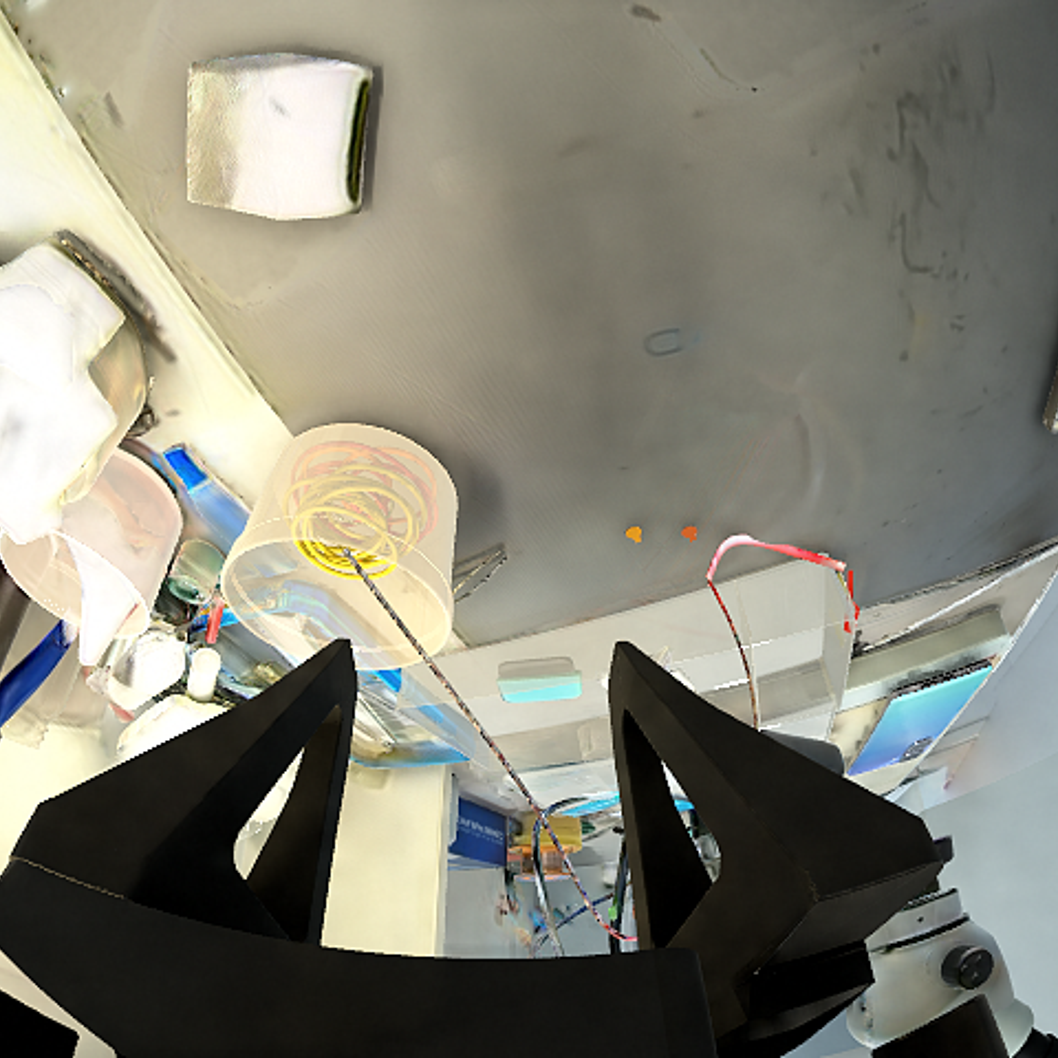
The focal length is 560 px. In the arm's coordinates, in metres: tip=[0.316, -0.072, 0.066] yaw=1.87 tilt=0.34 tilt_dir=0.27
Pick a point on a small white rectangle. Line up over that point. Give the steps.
Small white rectangle: at (250, 146)
Going straight down, the gripper lands at: (489, 444)
Error right in the picture ≈ -0.052 m
Error up in the picture ≈ 0.091 m
Picture right, in the arm's axes = (cos(yaw), sin(yaw)) = (cos(1.87), sin(1.87)) = (-0.295, 0.956)
Picture up, in the arm's axes = (-sin(yaw), cos(yaw)) = (-0.956, -0.295)
Move = error right × picture right + error up × picture up = -0.052 × (-0.295, 0.956) + 0.091 × (-0.956, -0.295) = (-0.072, -0.077) m
New position = tip + move = (0.316, -0.072) + (-0.072, -0.077) = (0.244, -0.149) m
Length of the move = √((-0.072)² + (-0.077)²) = 0.105 m
Lined up before moving (within 0.02 m)? 0.105 ≥ 0.02, so no
